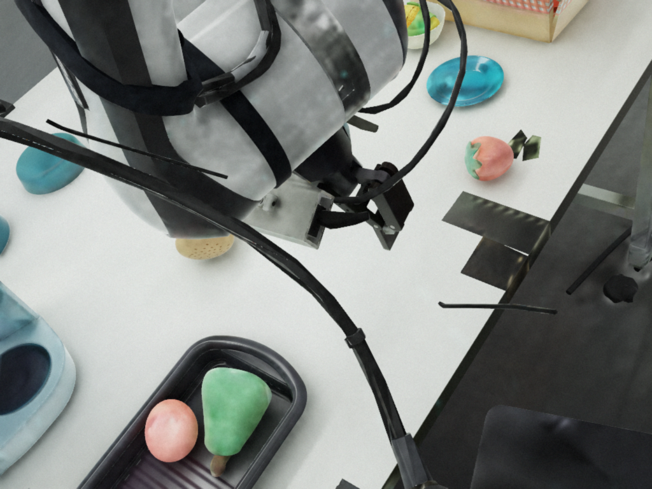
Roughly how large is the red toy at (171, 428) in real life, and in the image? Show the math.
Real span ≈ 5.8 cm
Opposite edges: (171, 399), (171, 462)
Span in pixels = 462 − 399 = 63 px
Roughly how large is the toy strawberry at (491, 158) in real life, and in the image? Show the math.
Real span ≈ 5.4 cm
Opposite edges: (464, 158), (513, 158)
Span in pixels = 513 − 464 = 49 px
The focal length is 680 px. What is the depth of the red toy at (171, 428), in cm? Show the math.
Depth = focal length × real span ÷ span in pixels = 680 × 5.8 ÷ 63 = 62.6 cm
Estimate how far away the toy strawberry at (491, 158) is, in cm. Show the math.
Depth = focal length × real span ÷ span in pixels = 680 × 5.4 ÷ 49 = 74.9 cm
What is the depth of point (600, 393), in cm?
137.2
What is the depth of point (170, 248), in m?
0.847
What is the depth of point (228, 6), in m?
0.326
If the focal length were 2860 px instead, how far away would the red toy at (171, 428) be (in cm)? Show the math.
Depth = focal length × real span ÷ span in pixels = 2860 × 5.8 ÷ 63 = 263.3 cm
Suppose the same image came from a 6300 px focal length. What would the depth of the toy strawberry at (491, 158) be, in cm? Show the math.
Depth = focal length × real span ÷ span in pixels = 6300 × 5.4 ÷ 49 = 694.3 cm
